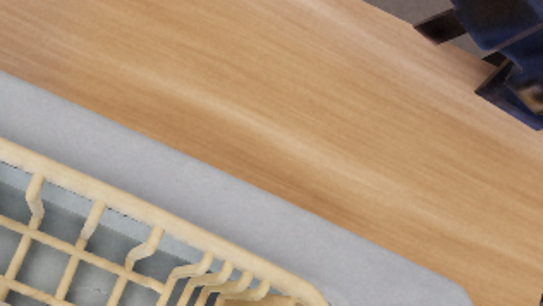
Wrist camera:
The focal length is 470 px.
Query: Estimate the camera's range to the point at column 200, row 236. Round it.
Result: 18 cm
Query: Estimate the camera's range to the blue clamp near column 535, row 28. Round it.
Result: 30 cm
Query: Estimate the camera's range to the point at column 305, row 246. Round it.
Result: 20 cm
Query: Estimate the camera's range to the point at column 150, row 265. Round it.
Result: 23 cm
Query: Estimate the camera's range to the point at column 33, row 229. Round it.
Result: 20 cm
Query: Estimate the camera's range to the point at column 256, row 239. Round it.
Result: 20 cm
